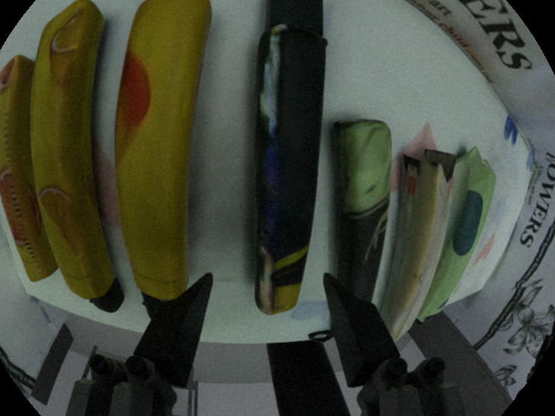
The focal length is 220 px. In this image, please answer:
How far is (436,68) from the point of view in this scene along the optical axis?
142mm

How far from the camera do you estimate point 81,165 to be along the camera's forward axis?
0.103 meters

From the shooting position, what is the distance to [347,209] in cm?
15.2

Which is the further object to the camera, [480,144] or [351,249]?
[480,144]

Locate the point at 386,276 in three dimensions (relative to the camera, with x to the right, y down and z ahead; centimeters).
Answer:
(13.4, 8.4, 23.2)

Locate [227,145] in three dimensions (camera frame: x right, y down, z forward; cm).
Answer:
(-3.5, -4.4, 14.4)

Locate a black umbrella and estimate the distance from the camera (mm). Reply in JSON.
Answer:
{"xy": [358, 251], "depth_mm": 155}

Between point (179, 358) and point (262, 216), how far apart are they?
91 millimetres

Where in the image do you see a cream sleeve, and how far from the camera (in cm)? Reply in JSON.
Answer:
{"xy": [426, 182], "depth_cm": 14.6}

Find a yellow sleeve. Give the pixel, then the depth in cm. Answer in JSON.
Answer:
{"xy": [178, 63], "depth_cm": 8.1}

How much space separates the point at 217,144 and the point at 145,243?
8.3 centimetres

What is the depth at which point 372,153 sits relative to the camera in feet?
0.402

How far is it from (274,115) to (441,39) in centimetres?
22.0

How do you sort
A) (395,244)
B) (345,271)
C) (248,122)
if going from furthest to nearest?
(395,244)
(345,271)
(248,122)

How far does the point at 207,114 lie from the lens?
5.21 inches

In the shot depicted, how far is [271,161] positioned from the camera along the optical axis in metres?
0.115

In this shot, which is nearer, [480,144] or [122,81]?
[122,81]

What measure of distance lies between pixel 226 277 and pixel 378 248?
0.135 meters

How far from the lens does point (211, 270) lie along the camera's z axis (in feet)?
0.597

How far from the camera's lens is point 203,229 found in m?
0.165
